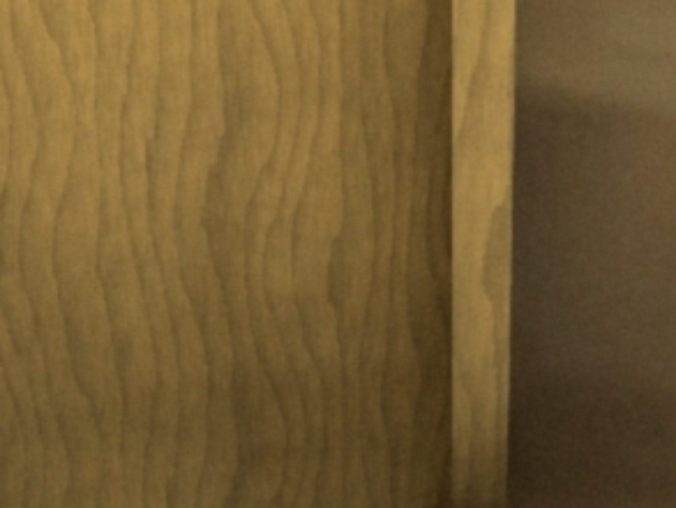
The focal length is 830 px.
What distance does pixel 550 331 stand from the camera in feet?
0.55

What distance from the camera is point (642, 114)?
156 mm

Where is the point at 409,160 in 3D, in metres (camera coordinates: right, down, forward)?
(0.013, -0.016, 0.144)

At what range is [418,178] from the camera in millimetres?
145

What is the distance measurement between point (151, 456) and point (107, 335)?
0.03 meters

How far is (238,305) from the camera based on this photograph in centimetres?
15.5

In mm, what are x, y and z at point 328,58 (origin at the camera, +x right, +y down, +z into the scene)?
(-1, -33, 142)

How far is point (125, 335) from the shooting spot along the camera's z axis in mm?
159

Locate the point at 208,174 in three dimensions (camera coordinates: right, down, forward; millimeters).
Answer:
(-22, -14, 149)

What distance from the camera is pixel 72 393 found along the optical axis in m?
0.16

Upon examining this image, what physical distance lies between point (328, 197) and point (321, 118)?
0.01 m

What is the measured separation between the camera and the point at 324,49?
0.464 feet

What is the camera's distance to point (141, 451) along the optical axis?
164mm

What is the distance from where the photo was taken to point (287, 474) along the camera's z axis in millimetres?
162
